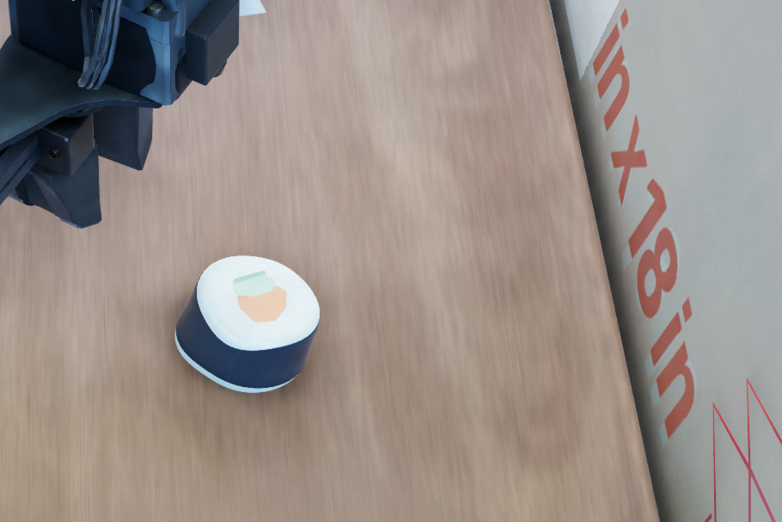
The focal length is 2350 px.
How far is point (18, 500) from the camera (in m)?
0.66
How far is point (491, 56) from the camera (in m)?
0.78
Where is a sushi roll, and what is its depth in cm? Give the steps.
Pixel: (275, 321)
Edge pixels: (220, 384), (280, 264)
Apparent size = sqrt((280 - 220)^2 + (384 - 264)^2) = 134 px
Actual size: about 4.0 cm
Distance from the camera = focal length * actual size / apparent size = 2350 * 4.0 / 134 = 70.1 cm
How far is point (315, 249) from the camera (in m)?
0.72
